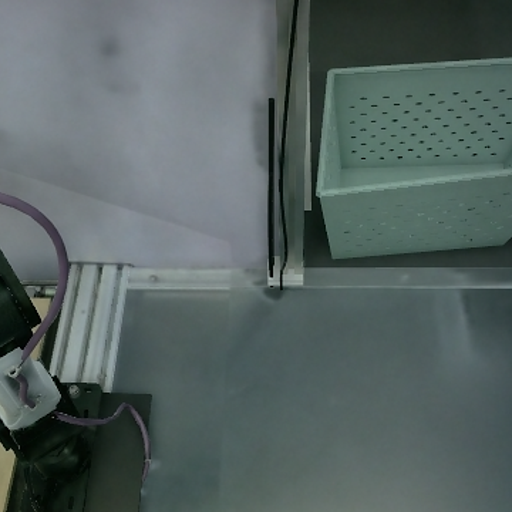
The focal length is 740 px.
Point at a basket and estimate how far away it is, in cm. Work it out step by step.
Pixel: (380, 224)
Opposite edges: (446, 61), (458, 248)
Apparent size = sqrt((458 - 446)^2 + (248 - 61)^2) = 187 px
Real size ≈ 25.5 cm
Depth = focal length * real size / apparent size = 740 * 25.5 / 187 = 100.9 cm
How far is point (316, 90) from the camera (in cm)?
126.1
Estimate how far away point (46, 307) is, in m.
1.06
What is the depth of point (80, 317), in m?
1.04
